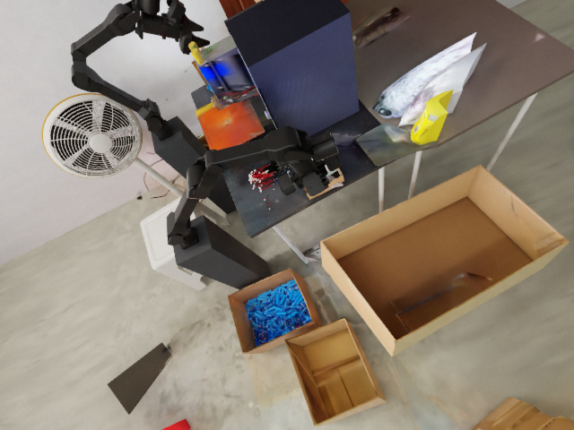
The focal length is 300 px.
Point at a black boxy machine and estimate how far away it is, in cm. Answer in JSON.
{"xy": [265, 44], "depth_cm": 80.7}
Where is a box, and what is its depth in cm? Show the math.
Pixel: (243, 339)
Edges: (236, 327), (310, 296)
Size in pixels = sqrt((310 - 236)^2 + (327 - 296)^2) = 80 px
Physical size: about 37.8 cm
Distance from the camera = focal length * physical size / size in pixels = 300 * 37.8 / 80 = 141.8 cm
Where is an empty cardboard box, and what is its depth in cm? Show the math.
Pixel: (342, 390)
Edges: (300, 384), (367, 359)
Size in pixels = sqrt((367 - 300)^2 + (384 - 359)^2) = 72 px
Physical size: about 29.8 cm
Distance from the camera = focal length * physical size / size in pixels = 300 * 29.8 / 72 = 124.2 cm
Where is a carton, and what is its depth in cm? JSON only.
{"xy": [507, 420], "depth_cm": 106.1}
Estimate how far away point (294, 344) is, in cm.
138.2
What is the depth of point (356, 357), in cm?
140.2
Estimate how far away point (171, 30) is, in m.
0.981
